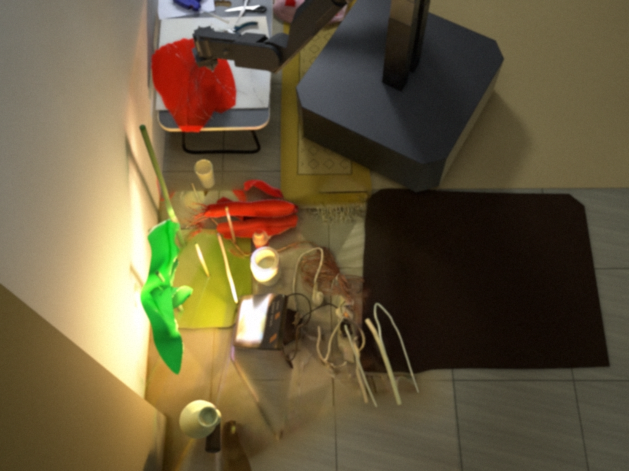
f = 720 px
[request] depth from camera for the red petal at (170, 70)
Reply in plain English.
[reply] 2.63 metres from the camera.
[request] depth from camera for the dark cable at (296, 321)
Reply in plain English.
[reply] 2.41 metres from the camera.
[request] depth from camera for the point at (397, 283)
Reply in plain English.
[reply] 2.56 metres from the camera.
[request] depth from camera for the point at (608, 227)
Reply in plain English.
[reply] 2.64 metres from the camera.
